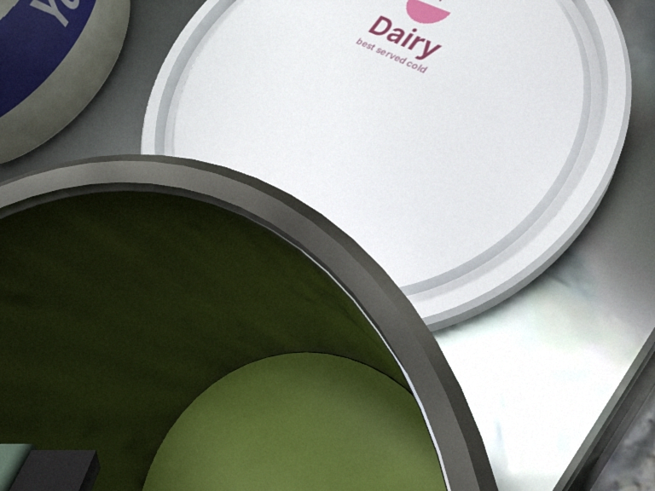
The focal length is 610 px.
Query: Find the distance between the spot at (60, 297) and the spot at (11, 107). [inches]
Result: roughly 9.2 in
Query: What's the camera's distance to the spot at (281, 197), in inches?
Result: roughly 5.4 in
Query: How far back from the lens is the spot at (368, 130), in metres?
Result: roughly 0.337 m
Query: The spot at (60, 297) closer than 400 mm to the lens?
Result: yep
